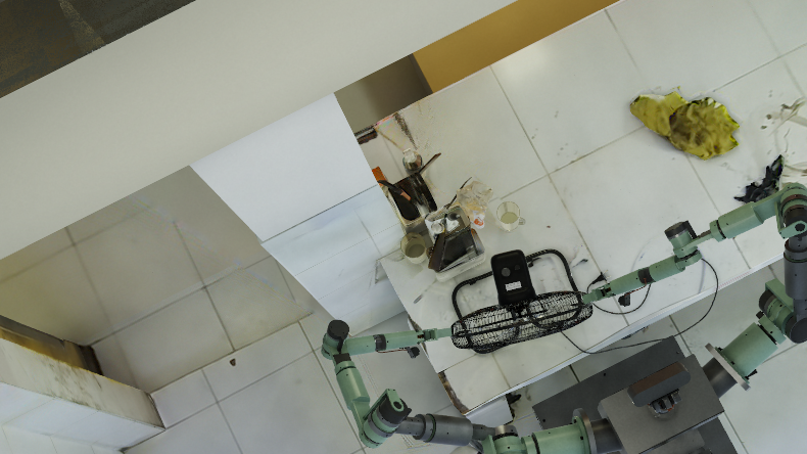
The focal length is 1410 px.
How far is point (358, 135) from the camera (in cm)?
439.6
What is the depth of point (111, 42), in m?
2.212
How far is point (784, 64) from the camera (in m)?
4.309
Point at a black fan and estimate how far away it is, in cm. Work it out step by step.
Pixel: (520, 296)
Endpoints: (452, 301), (570, 273)
Span in the image = √((570 − 452)² + (301 − 273)²) = 121 px
Physical span ≈ 36.6 cm
Depth = focal length × physical span ÷ span in the image = 1410 × 36.6 ÷ 121 = 426.5 cm
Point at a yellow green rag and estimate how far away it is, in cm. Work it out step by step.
Pixel: (683, 122)
Endpoints: (651, 94), (734, 148)
Span in the image = √((734 − 651)² + (148 − 94)²) = 99 px
Physical span ≈ 30.2 cm
Depth = focal length × physical span ÷ span in the image = 1410 × 30.2 ÷ 99 = 430.1 cm
